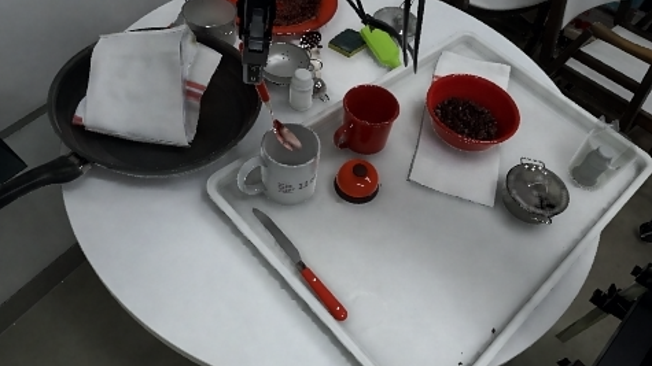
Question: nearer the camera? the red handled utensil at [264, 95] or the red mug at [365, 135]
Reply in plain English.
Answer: Of the red handled utensil at [264, 95] and the red mug at [365, 135], nearest the camera position is the red handled utensil.

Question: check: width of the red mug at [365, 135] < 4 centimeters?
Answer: No

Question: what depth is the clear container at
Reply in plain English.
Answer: Seen from the camera, the clear container lies at a depth of 80.7 centimeters.

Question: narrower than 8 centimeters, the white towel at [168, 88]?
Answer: No

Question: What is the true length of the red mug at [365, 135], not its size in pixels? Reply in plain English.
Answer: The longest side of the red mug at [365, 135] is approximately 11.5 centimeters.

